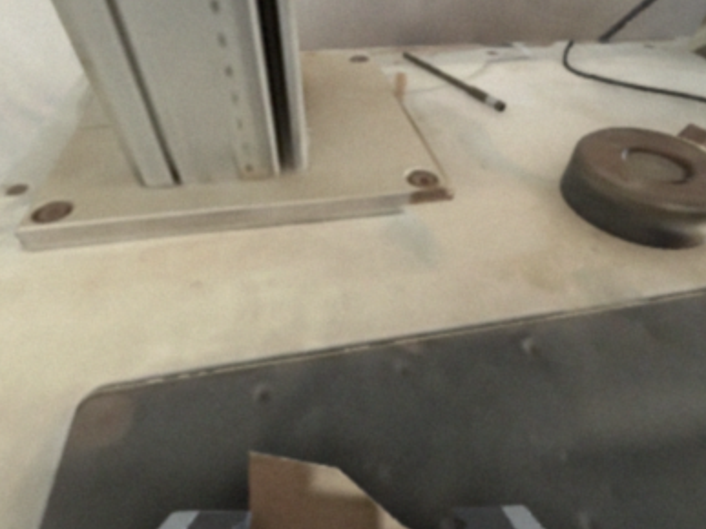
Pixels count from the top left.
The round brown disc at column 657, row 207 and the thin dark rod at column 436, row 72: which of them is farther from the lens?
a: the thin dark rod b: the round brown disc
a
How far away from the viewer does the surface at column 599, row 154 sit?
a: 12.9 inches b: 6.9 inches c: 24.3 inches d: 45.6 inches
b
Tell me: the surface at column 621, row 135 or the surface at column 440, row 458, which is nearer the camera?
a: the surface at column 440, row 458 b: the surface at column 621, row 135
a
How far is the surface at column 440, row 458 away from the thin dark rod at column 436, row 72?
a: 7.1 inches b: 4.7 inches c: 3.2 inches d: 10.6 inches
d
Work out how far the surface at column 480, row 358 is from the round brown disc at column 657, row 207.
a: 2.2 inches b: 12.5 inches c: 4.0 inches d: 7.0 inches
c
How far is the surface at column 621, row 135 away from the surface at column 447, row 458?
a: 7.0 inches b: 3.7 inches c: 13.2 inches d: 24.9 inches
a
